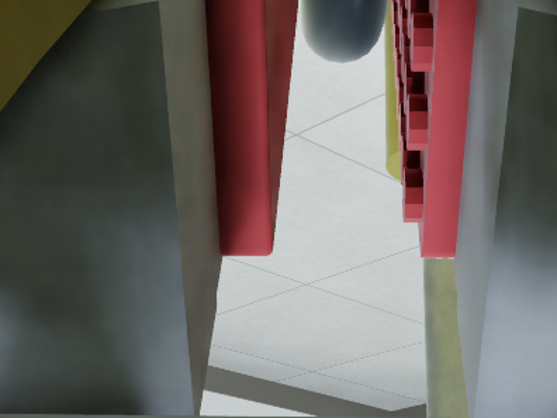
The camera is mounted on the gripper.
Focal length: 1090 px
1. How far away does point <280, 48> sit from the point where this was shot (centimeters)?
6.8 centimeters.
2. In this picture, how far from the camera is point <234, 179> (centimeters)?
6.1 centimeters.
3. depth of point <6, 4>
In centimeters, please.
3.3 centimeters.
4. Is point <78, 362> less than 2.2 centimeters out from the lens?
No.
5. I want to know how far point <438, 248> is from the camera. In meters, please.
0.063 meters.
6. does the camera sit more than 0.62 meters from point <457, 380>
No.
